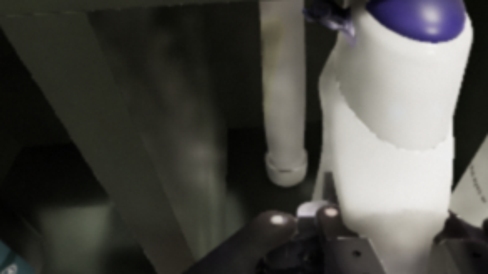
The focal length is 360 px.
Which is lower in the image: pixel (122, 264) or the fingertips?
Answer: Pixel (122, 264).
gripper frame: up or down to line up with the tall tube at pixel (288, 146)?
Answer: Down.
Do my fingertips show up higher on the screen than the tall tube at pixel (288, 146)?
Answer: No.
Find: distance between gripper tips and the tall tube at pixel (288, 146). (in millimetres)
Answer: 127 millimeters.
